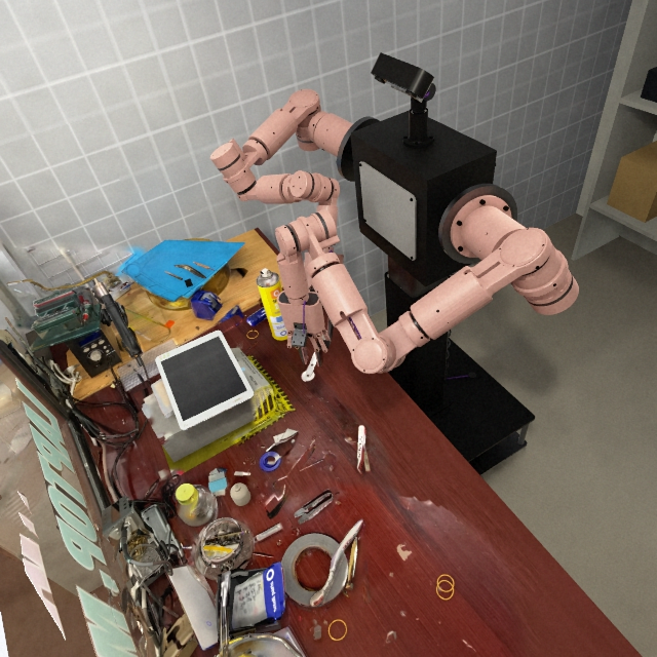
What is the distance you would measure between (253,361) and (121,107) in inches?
32.41

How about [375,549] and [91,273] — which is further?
[91,273]

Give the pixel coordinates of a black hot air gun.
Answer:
[117,315]

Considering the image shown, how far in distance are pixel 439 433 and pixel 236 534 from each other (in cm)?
51.0

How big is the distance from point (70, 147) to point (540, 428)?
6.289ft

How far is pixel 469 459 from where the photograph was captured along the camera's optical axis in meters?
1.59

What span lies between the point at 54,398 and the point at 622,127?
242.5 centimetres

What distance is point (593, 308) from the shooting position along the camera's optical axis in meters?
2.40

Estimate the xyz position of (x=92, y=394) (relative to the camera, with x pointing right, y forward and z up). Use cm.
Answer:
(-66.5, 140.3, -18.7)

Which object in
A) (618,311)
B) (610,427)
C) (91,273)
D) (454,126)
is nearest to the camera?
(91,273)

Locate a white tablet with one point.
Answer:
[211,374]

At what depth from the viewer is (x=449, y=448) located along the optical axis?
3.771ft

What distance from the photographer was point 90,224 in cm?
157.7

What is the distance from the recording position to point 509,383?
2154 millimetres

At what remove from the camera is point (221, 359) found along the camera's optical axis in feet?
3.93

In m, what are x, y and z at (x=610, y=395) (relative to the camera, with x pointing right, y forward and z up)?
(1.162, 2.050, -0.277)

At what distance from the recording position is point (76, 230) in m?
1.57

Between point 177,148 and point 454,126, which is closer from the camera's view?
point 177,148

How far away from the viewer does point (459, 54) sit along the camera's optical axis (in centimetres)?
189.2

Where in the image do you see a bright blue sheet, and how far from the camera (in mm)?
(163, 282), 1574 mm
